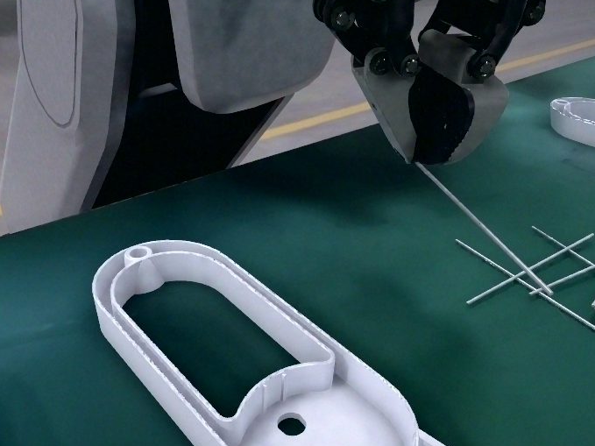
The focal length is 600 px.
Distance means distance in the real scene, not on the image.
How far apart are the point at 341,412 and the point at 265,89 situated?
0.976 ft

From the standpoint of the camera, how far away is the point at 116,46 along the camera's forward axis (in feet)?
1.368

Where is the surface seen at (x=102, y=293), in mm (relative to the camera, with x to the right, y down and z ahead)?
(-85, 31, 262)

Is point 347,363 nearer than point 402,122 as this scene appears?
Yes

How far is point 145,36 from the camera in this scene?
0.420 meters

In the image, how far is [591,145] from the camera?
0.453 m

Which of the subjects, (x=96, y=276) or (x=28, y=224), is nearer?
(x=96, y=276)

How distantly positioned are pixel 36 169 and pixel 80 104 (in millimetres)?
172

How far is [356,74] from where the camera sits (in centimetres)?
24.6

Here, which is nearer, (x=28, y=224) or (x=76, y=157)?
(x=76, y=157)

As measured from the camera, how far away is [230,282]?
269 millimetres

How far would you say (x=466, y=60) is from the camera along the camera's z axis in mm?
230

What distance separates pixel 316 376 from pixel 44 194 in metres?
0.471

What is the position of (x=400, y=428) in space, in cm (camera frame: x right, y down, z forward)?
(3.6, 7.2, 21.0)

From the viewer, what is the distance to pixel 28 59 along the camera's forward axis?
502mm

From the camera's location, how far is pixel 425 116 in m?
0.256

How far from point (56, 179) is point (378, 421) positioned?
44.3 centimetres
